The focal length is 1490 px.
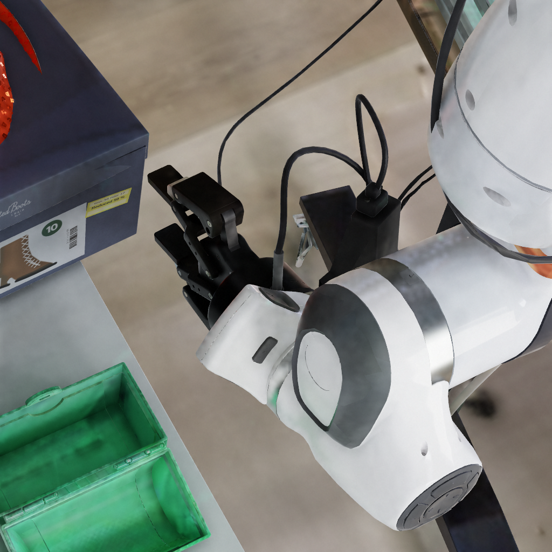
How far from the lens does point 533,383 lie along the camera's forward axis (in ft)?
6.415

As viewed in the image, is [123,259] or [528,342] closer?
[528,342]

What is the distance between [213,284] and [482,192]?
1.387 feet

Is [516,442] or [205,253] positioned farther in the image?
[516,442]

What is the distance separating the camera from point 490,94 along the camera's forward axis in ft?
2.292

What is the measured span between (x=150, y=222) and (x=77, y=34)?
35.1 cm

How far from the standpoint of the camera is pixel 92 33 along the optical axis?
221.0cm

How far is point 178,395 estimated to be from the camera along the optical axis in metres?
1.901

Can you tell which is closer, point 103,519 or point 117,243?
point 103,519

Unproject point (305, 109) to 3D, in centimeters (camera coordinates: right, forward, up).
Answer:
(4.3, 216.6, 24.1)

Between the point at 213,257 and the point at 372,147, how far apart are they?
3.501 ft

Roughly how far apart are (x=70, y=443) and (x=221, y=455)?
27.00 inches

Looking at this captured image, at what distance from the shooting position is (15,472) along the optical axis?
117.2 cm

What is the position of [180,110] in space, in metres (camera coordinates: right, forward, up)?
(-0.137, 2.147, 0.238)

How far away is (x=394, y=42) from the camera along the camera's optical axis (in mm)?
2249

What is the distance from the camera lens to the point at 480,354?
947 mm

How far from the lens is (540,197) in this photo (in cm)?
71.9

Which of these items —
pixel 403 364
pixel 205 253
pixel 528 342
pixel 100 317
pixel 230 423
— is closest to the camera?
pixel 403 364

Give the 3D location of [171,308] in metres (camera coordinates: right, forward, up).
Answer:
(-0.137, 1.970, -0.042)

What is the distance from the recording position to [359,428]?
942 millimetres

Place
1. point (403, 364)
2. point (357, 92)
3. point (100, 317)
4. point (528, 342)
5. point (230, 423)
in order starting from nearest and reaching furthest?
point (403, 364), point (528, 342), point (100, 317), point (230, 423), point (357, 92)

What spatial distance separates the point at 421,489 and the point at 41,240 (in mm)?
427

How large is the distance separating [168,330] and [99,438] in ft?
2.492
